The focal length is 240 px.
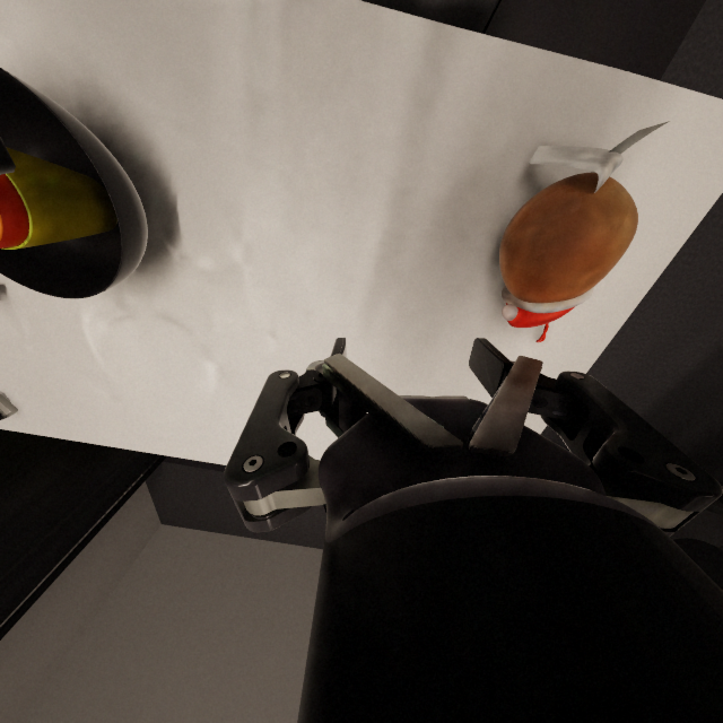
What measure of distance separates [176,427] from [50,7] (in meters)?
0.472

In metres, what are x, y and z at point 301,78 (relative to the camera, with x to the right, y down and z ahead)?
(-0.053, -0.246, 0.207)

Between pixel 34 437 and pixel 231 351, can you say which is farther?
pixel 34 437

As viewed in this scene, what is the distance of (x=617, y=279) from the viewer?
27.4cm

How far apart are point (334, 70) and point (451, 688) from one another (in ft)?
1.101

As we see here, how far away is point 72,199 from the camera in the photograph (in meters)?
0.211

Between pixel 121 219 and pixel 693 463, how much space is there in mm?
368

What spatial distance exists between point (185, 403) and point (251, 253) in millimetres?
281

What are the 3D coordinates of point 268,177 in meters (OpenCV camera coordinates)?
(-0.095, -0.187, 0.242)

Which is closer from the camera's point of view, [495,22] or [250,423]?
[250,423]

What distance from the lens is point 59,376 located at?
378 millimetres

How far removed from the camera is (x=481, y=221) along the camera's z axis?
0.252 meters

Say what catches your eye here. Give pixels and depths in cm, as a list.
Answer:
- yellow cup (75, 197): 21.3 cm

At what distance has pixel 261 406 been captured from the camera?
0.091 meters

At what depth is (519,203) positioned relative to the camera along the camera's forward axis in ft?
0.798

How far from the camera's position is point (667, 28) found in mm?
647

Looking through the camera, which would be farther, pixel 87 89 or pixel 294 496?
pixel 87 89

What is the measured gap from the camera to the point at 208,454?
455mm
